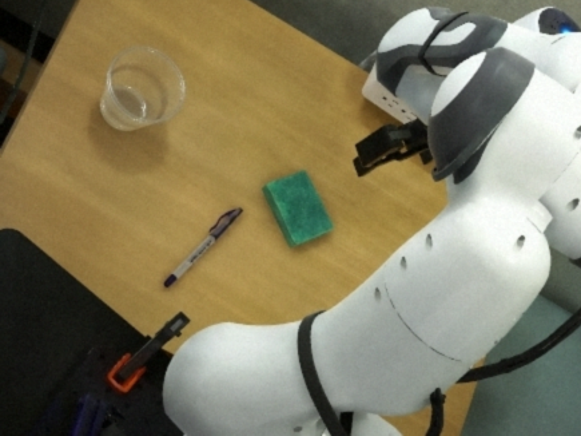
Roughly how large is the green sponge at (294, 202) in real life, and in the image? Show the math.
Actual size: about 8.2 cm
Edge pixels: (283, 178), (312, 239)
Size in the image = sqrt((312 - 283)^2 + (239 - 178)^2) = 68 px
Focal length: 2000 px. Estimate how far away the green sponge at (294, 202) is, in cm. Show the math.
Depth = focal length * actual size / size in the image = 2000 * 8.2 / 68 = 241.2 cm
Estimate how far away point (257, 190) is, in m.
2.42
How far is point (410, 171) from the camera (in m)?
2.54
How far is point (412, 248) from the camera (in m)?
1.57
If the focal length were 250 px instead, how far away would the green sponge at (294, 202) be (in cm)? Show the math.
Depth = focal length * actual size / size in the image = 250 * 8.2 / 68 = 30.1 cm
